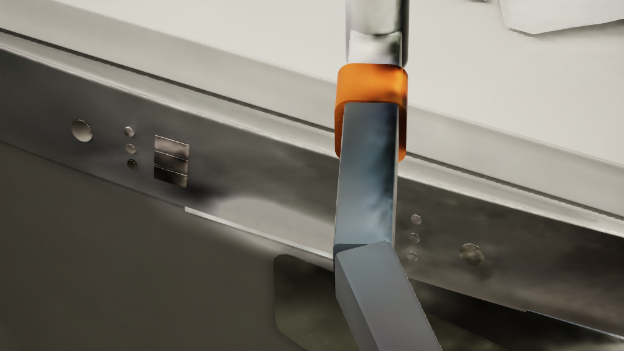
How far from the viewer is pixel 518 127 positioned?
1.19 metres

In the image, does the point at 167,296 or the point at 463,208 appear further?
the point at 167,296

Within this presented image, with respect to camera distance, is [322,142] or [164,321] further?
[164,321]

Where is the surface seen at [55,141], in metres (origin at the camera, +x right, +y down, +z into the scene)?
(-0.187, -0.025, 1.359)

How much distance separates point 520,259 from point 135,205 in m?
0.30

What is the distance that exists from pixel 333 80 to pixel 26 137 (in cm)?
26.7

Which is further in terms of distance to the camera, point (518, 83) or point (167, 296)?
point (167, 296)

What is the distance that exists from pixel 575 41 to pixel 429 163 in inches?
5.06

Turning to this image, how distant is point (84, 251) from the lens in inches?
56.82

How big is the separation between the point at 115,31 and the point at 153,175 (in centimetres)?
10.9

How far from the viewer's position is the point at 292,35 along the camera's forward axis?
49.70 inches

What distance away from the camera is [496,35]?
1.26 meters

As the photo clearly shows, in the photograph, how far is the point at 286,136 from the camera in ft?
4.15

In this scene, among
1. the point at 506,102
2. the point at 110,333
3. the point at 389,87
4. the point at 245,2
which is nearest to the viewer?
the point at 389,87

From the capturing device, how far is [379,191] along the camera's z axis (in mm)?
680

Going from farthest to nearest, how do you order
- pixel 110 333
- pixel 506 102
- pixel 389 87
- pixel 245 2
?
pixel 110 333
pixel 245 2
pixel 506 102
pixel 389 87

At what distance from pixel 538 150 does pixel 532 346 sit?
0.528 feet

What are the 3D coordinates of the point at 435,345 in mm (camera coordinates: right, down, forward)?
(41, 57, 626)

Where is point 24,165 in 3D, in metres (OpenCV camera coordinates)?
(-0.216, -0.008, 1.403)

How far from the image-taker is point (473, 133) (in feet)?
3.95

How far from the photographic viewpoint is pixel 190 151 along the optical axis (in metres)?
1.30

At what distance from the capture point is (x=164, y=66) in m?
1.29

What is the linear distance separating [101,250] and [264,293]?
0.468 ft
